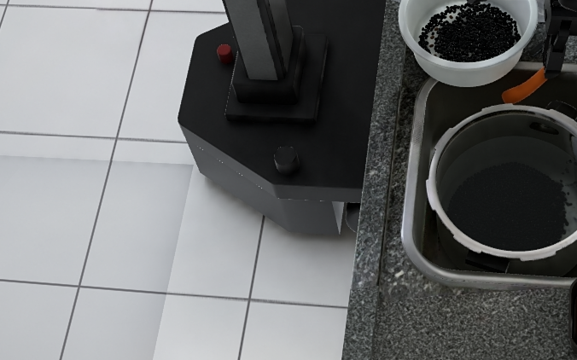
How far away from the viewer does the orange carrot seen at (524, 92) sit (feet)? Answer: 6.7 feet
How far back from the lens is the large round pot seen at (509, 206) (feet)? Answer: 6.6 feet
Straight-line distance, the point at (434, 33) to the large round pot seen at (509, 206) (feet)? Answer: 1.2 feet
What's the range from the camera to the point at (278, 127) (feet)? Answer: 8.6 feet
